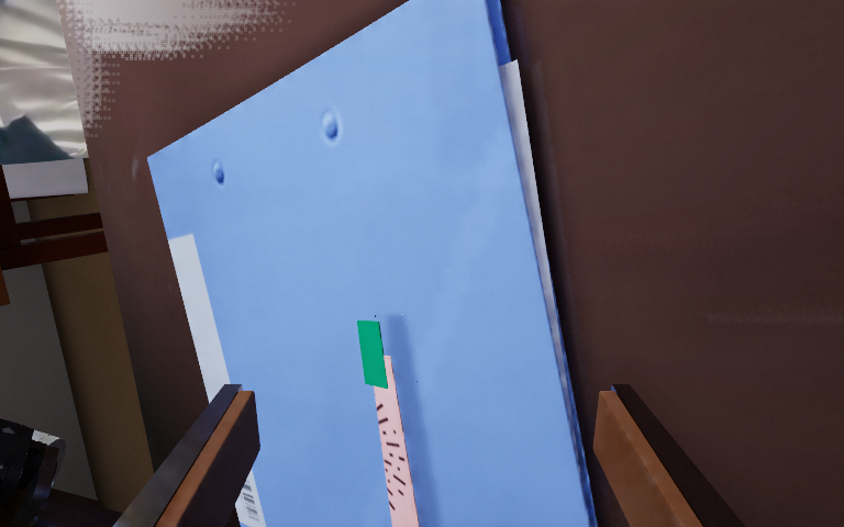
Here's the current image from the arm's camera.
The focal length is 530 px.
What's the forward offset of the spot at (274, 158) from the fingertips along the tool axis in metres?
0.123 m

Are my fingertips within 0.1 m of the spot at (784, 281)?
Yes

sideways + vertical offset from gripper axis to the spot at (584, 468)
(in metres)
0.046 m right / 0.037 m down

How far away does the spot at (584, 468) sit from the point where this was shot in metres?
0.155 m

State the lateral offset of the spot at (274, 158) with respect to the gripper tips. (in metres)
0.062 m left

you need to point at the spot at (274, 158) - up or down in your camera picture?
Up

